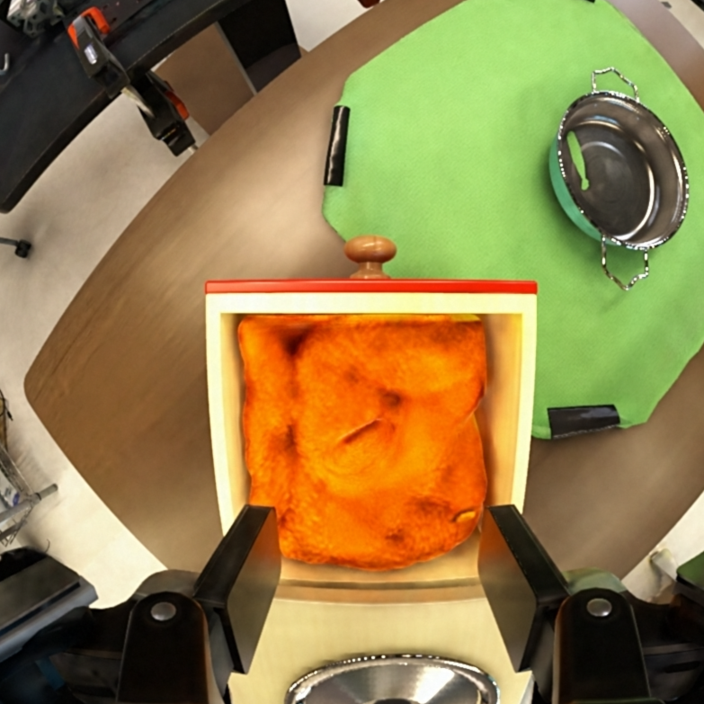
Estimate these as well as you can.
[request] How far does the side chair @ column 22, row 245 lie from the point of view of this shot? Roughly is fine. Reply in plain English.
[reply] From the viewpoint of this photo, the side chair @ column 22, row 245 is 37 in away.
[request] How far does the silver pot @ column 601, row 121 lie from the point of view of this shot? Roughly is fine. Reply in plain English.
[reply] From the viewpoint of this photo, the silver pot @ column 601, row 121 is 8 in away.
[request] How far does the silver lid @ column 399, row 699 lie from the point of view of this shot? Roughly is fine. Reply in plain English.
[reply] From the viewpoint of this photo, the silver lid @ column 399, row 699 is 5 in away.
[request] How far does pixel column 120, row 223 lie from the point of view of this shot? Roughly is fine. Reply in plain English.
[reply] From the viewpoint of this photo, pixel column 120, row 223 is 37 in away.
